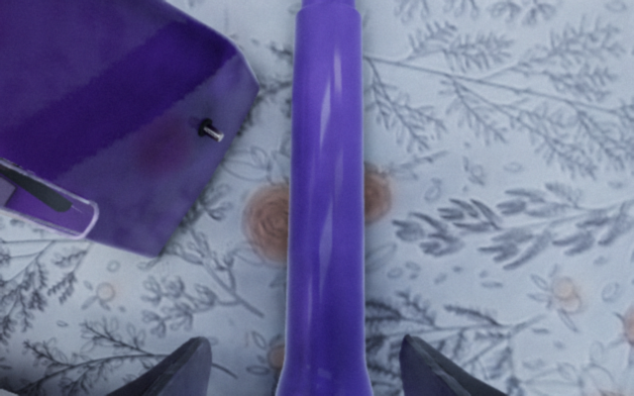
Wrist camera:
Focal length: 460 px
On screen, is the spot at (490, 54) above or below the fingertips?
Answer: above
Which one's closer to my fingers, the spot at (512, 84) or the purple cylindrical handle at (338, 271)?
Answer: the purple cylindrical handle at (338, 271)
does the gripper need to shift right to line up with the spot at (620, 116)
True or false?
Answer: true
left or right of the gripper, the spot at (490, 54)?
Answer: right
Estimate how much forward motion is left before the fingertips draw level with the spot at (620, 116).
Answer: around 10.8 cm
